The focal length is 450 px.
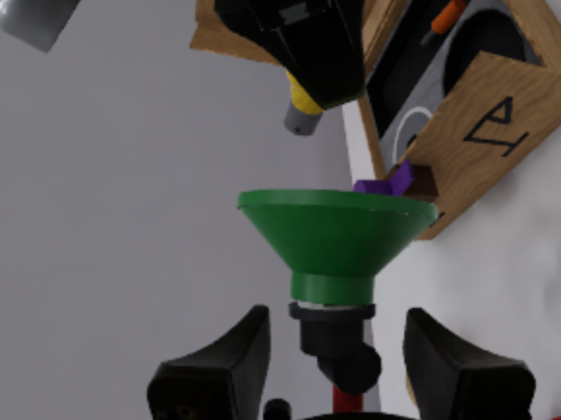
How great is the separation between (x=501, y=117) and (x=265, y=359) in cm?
18.2

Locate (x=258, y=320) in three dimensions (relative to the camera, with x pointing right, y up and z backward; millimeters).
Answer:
(-8, -40, -159)

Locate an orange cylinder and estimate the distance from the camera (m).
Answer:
(457,2), 0.304 m

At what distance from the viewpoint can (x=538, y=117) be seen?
22.9 centimetres

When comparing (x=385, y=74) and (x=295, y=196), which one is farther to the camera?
(x=385, y=74)

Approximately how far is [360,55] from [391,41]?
0.857ft

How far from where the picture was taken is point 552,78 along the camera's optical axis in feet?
0.649

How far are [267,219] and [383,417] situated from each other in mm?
78

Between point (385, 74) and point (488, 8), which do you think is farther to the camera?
point (385, 74)

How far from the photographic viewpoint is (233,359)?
124 mm

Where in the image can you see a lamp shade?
[329,264]

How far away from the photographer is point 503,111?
0.733ft

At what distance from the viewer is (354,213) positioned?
5.27 inches

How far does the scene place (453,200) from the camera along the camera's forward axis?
12.61 inches

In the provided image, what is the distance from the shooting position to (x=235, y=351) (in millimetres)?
132

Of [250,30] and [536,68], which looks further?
[536,68]

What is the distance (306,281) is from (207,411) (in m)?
0.061

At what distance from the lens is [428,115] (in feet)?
1.106

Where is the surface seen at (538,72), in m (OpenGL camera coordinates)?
(0.129, 0.072, -0.194)
